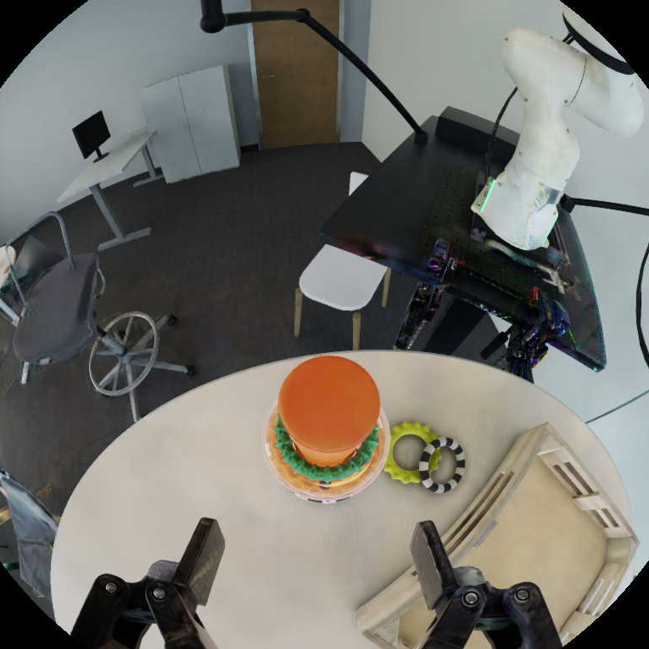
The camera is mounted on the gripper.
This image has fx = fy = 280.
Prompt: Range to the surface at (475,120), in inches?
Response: 32.3 in

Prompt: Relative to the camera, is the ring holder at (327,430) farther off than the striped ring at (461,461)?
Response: no

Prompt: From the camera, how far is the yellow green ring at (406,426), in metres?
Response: 0.268 m

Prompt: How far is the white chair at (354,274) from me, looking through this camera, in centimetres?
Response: 121.4 cm

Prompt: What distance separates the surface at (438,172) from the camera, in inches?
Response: 25.2 in

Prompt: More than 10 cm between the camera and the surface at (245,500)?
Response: yes

